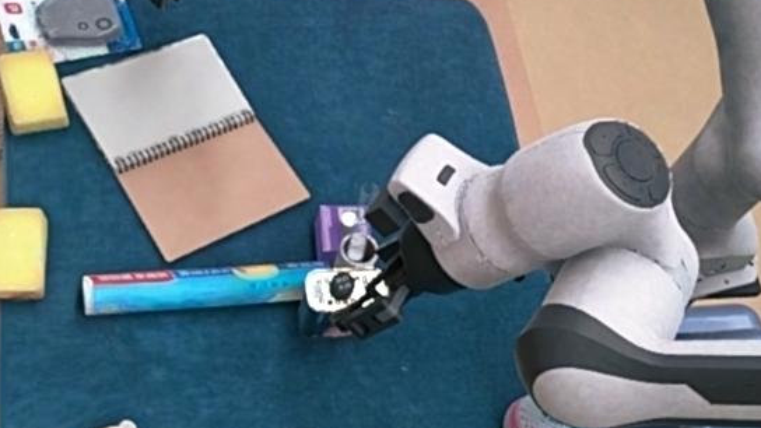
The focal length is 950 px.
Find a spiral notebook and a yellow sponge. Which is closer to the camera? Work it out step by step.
Spiral notebook: pixel (178, 108), depth ≈ 128.8 cm
Yellow sponge: pixel (23, 232), depth ≈ 113.7 cm
Compare the depths: 113.7 < 128.8
Answer: yellow sponge
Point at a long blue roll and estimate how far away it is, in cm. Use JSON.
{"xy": [273, 288], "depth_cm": 116.3}
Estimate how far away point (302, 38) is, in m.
1.398
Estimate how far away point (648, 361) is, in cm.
61.7
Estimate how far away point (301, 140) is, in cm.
131.6
